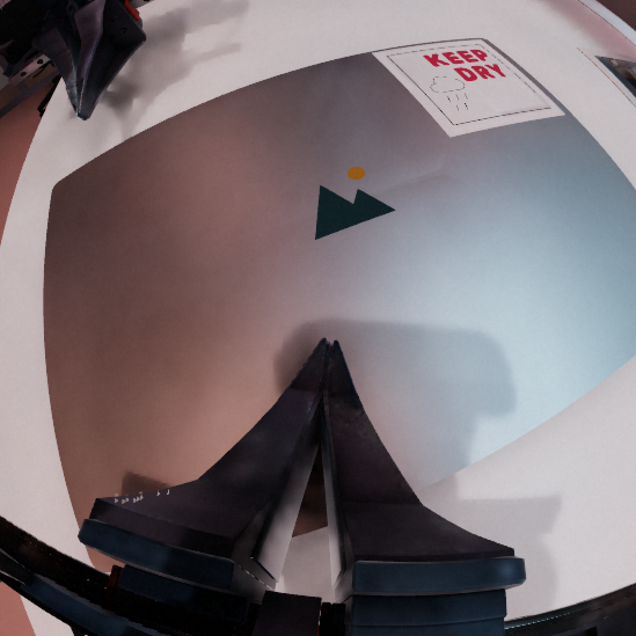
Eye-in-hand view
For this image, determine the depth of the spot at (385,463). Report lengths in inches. 2.8 in
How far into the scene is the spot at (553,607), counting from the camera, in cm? 9.8 cm
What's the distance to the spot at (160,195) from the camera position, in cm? 15.8 cm
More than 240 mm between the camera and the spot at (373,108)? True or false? false
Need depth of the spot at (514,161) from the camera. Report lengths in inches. 5.6 in
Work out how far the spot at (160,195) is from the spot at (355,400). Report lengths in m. 0.140 m
